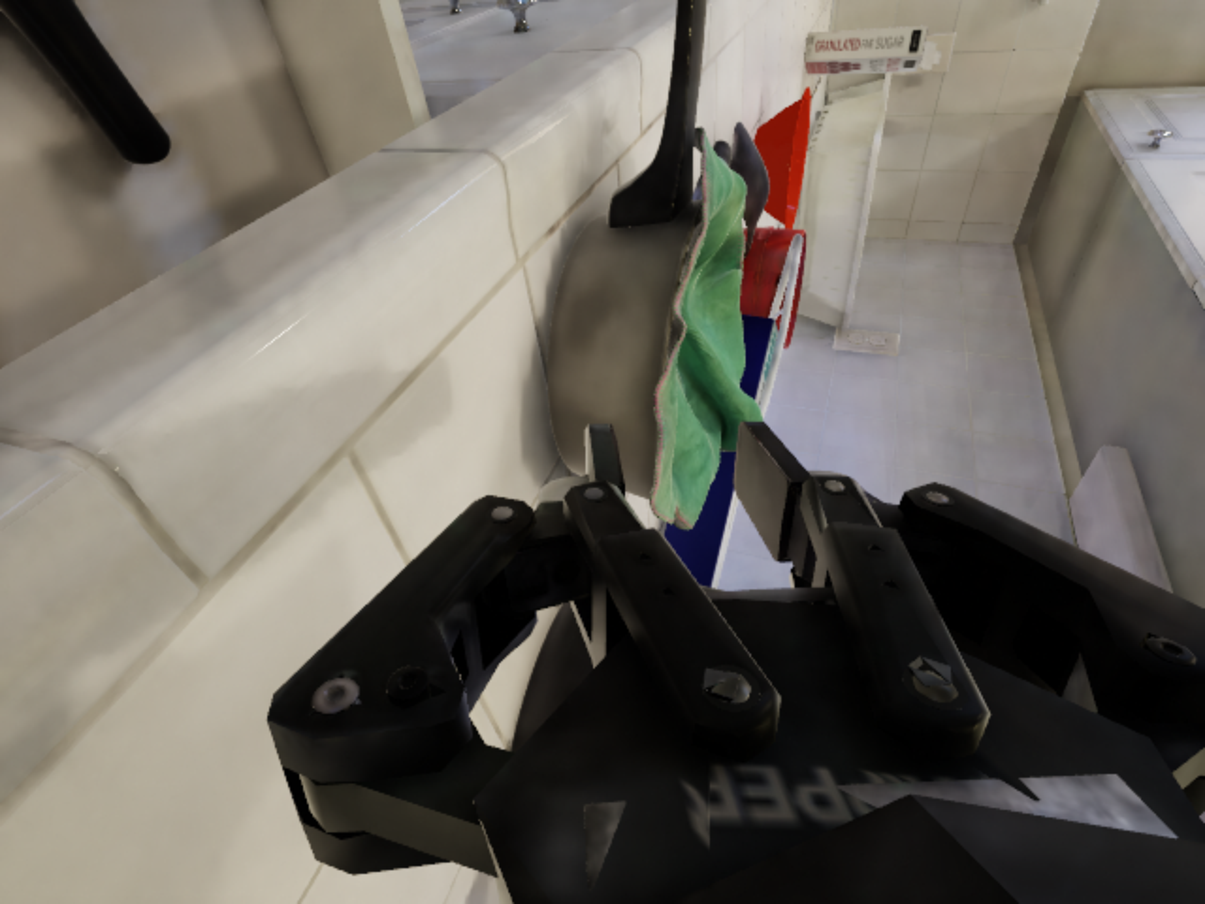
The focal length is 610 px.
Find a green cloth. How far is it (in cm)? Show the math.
Position in the image: (688, 411)
Edges: (705, 500), (718, 156)
Apparent size = sqrt((718 - 705)^2 + (500 - 156)^2) = 344 px
Physical size ≈ 17.0 cm
Distance = focal length * physical size / apparent size = 610 * 17.0 / 344 = 30.1 cm
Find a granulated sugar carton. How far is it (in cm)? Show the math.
Position in the image: (857, 55)
Edges: (804, 54), (935, 48)
Apparent size = sqrt((935 - 804)^2 + (54 - 48)^2) = 131 px
Physical size ≈ 20.7 cm
Distance = focal length * physical size / apparent size = 610 * 20.7 / 131 = 96.4 cm
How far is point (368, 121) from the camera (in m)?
0.338
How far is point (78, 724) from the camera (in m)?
0.116
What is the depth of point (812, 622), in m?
0.094
